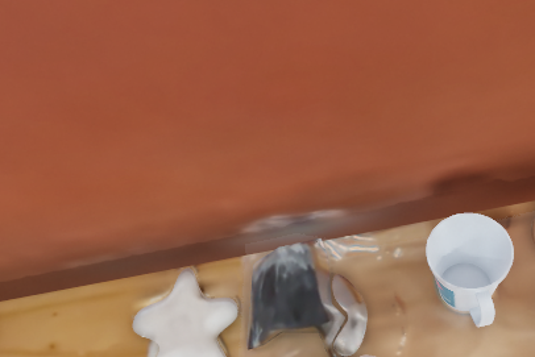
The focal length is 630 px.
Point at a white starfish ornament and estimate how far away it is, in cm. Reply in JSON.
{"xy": [191, 323], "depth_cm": 76.3}
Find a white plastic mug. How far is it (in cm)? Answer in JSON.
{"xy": [472, 262], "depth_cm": 73.3}
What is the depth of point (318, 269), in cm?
77.0
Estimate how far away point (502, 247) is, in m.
0.670
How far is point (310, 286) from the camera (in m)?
0.764
